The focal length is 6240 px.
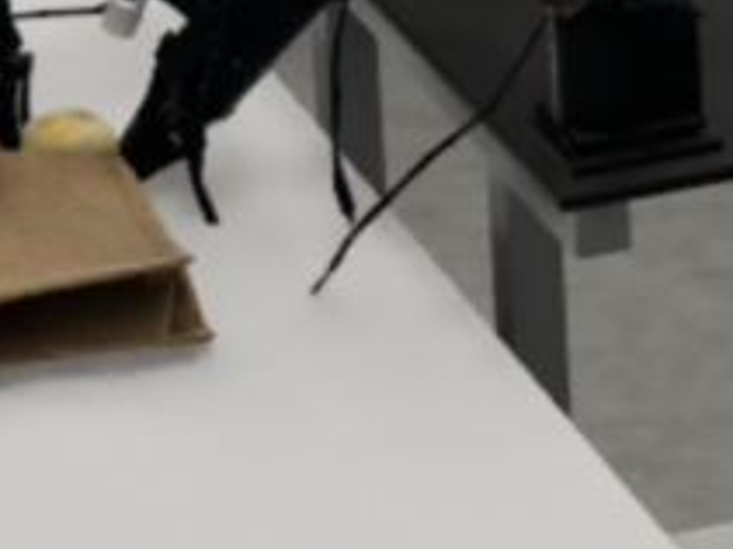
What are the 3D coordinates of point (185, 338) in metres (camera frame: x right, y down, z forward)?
(-0.120, 0.043, 4.130)

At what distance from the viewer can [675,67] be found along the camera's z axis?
4.111m

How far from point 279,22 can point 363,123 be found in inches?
12.75

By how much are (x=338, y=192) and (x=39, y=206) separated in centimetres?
20.5

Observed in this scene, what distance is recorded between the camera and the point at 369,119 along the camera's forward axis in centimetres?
463.5

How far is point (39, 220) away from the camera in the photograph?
4218mm

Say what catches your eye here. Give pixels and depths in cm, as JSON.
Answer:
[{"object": "brown bag", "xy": [50, 227], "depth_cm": 420.3}]

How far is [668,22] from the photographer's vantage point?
4.100 meters

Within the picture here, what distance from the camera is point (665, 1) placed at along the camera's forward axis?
410.6 cm

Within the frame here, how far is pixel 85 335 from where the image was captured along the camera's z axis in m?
4.132

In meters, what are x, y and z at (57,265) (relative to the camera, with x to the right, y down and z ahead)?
(-0.205, -0.006, 4.134)

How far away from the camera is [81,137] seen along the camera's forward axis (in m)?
4.378

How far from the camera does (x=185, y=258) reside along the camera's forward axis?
4100 millimetres
